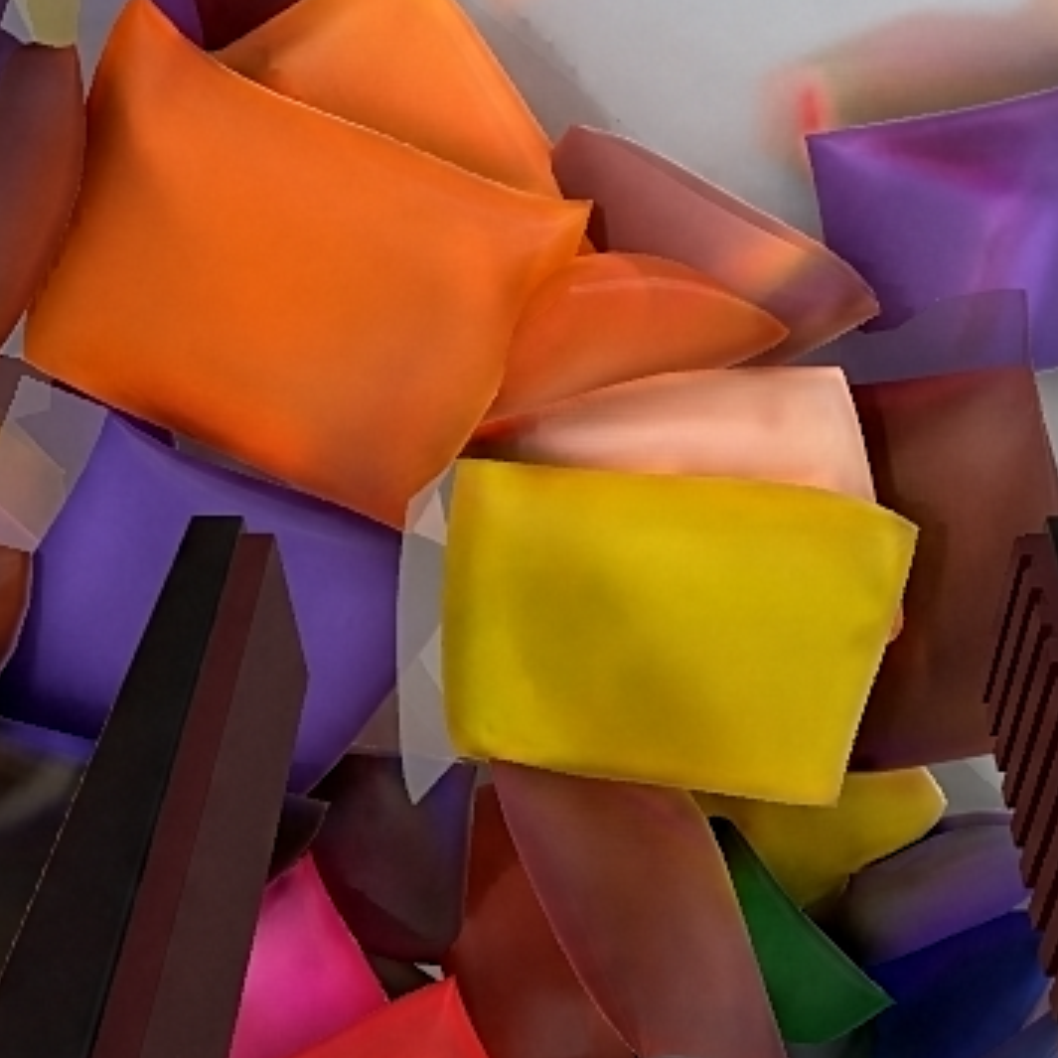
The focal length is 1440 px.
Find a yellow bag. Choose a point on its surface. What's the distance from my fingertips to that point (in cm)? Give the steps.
Where the fingertips would meet: at (644, 568), depth ≈ 14.1 cm
Yellow bag: at (612, 678), depth ≈ 19.5 cm
Forward = object depth - fingertip depth = 19.5 - 14.1 = 5.4 cm
Right of the fingertips ≈ -0.4 cm
Down from the fingertips ≈ 1.9 cm
Distance = √(forward² + right² + down²) = √(5.4² + (-0.4)² + 1.9²) = 5.7 cm
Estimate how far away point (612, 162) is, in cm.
18.0
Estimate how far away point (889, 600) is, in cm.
19.3
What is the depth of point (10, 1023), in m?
0.09
